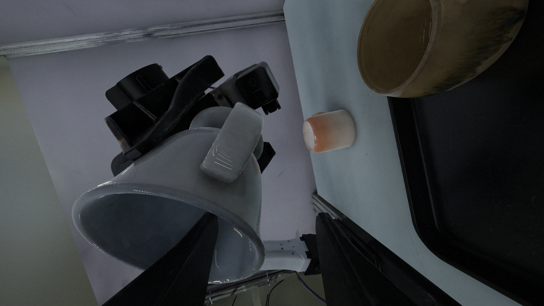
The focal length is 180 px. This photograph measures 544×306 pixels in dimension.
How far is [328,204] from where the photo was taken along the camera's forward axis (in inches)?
26.78

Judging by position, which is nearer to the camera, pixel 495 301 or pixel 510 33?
pixel 510 33

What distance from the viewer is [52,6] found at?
473 mm

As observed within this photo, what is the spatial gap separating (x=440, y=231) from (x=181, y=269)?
32.2 cm

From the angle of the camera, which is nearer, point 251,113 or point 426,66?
point 251,113

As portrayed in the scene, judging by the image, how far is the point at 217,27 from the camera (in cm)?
65.4

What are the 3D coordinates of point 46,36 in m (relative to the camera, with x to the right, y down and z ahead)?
(-0.716, -0.371, 0.571)

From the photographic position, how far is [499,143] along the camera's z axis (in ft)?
0.549

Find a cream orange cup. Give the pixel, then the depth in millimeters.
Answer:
(324, 131), 371 millimeters

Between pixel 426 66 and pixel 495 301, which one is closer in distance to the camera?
pixel 426 66

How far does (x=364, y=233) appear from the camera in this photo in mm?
456

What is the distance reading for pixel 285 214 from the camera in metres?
0.783

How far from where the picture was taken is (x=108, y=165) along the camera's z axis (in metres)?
0.663

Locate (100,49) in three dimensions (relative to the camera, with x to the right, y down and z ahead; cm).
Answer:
(-59.8, -36.0, 62.6)

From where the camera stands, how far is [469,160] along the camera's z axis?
0.193 metres

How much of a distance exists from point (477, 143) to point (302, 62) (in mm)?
495

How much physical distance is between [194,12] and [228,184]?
2.462 feet

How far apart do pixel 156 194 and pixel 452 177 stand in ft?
0.971
